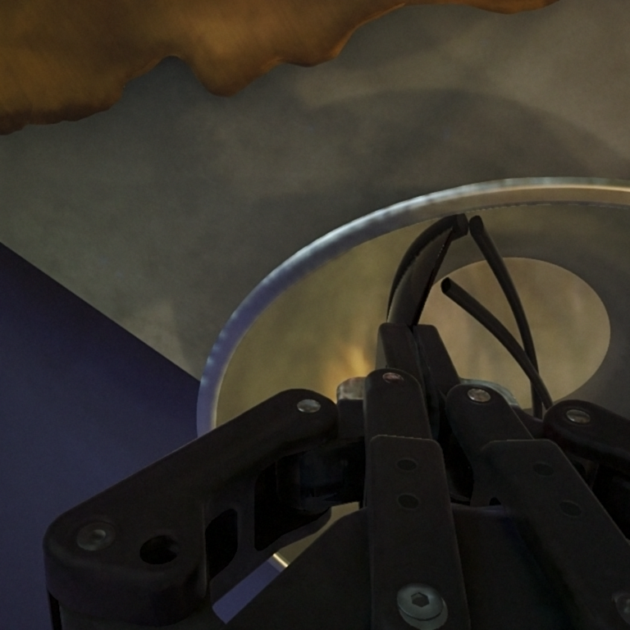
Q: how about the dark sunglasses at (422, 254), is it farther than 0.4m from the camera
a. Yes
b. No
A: b. No
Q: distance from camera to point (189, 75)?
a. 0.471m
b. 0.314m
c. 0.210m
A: c. 0.210m
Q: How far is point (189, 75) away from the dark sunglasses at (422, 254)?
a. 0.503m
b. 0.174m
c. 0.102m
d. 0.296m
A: c. 0.102m
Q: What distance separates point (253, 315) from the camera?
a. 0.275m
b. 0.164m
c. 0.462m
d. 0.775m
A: b. 0.164m
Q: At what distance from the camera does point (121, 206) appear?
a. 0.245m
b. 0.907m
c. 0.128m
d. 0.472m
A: a. 0.245m
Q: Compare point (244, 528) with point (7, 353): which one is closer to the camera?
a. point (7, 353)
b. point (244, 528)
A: b. point (244, 528)
